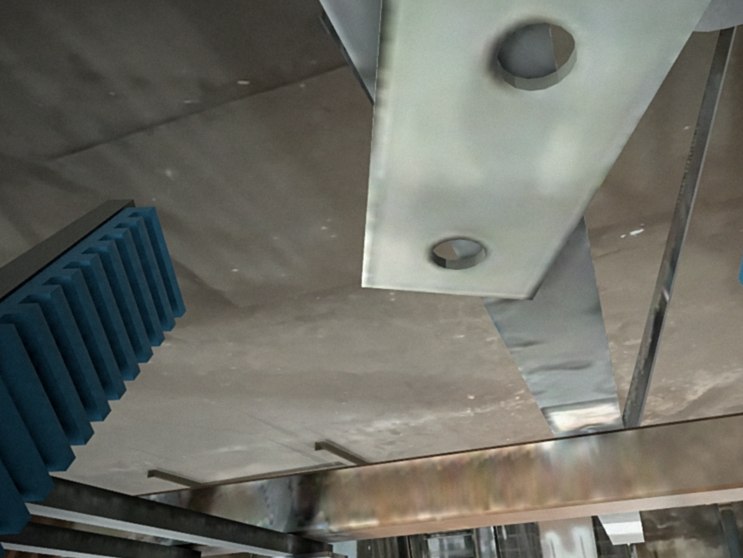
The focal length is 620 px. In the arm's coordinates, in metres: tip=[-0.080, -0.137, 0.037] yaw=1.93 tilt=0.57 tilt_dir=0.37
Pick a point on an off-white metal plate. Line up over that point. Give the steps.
Off-white metal plate: pixel (436, 120)
Spot straight below the gripper: (448, 68)
Gap right in the picture: about -0.002 m
Gap up in the picture: about -0.012 m
Picture right, in the arm's axes = (cos(yaw), sin(yaw)) = (cos(1.93), sin(1.93)) = (-0.352, 0.936)
Picture up, in the arm's axes = (-sin(yaw), cos(yaw)) = (-0.936, -0.352)
Move = gap right * picture right + gap up * picture up = -0.002 * (-0.352, 0.936) + (-0.012) * (-0.936, -0.352) = (0.012, 0.002) m
New position = tip + move = (-0.080, -0.137) + (0.012, 0.002) = (-0.068, -0.135) m
Length of the move = sqrt(0.012^2 + 0.002^2) = 0.012 m
Lined up already (within 0.02 m)? 0.012 < 0.02, so yes
